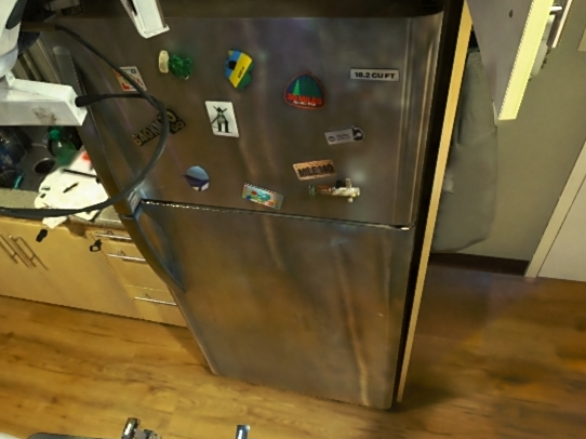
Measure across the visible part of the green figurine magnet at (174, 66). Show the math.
Real span ≈ 6.0 cm
Opposite edges: (159, 62), (192, 71)
Apparent span = √((192 - 159)² + (71 - 62)²) = 34 px
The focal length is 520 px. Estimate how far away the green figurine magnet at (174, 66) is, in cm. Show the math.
Distance from the camera = focal length · real span / apparent span = 520 · 6.0 / 34 = 91.8 cm
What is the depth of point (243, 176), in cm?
115.6
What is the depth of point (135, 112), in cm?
108.6
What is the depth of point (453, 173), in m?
1.626
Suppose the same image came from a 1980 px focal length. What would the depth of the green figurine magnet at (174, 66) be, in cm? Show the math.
Distance from the camera = focal length · real span / apparent span = 1980 · 6.0 / 34 = 349.4 cm
